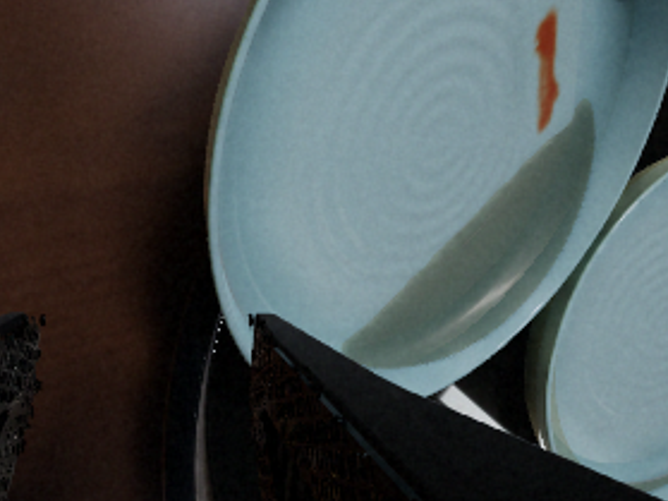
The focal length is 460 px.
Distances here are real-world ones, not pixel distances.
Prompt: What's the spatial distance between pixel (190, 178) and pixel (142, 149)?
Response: About 19 mm.

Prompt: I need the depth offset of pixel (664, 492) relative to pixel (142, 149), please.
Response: My estimate is 183 mm.

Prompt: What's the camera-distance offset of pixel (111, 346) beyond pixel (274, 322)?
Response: I'd say 70 mm.

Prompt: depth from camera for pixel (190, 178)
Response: That's 141 mm.

